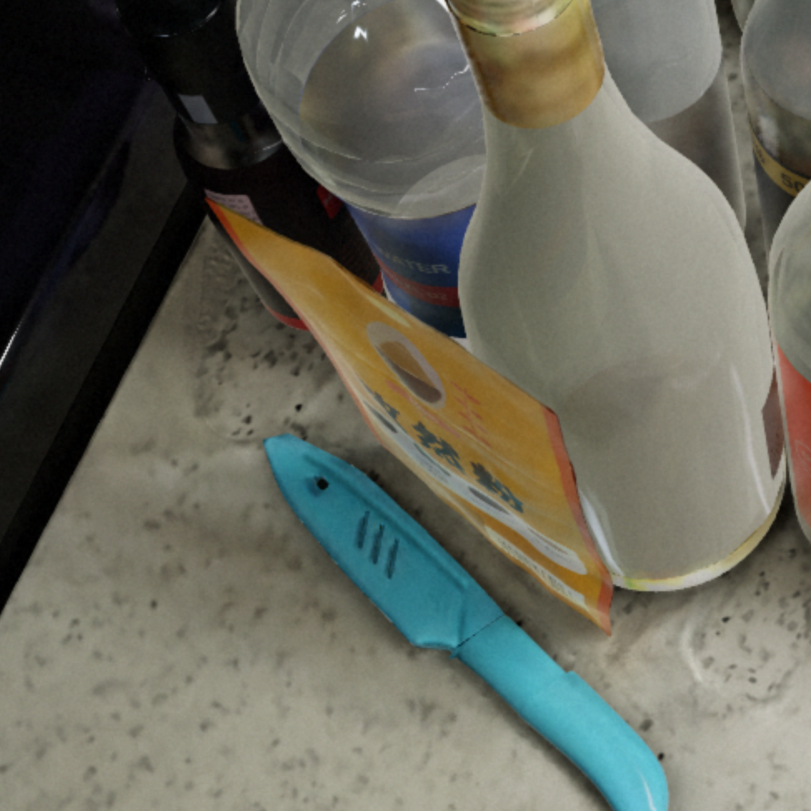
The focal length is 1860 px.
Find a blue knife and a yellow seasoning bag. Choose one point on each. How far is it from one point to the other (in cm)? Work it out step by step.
Blue knife: at (567, 728), depth ≈ 58.8 cm
Yellow seasoning bag: at (417, 383), depth ≈ 50.6 cm
Gap across the image ≈ 10.7 cm
Depth gap = 58.8 − 50.6 = 8.2 cm
Distance = √(gap across the image² + depth gap²) = √(10.7² + 8.2²) = 13.5 cm
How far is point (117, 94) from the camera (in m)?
0.642
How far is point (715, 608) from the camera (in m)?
0.608
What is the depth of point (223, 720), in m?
0.621
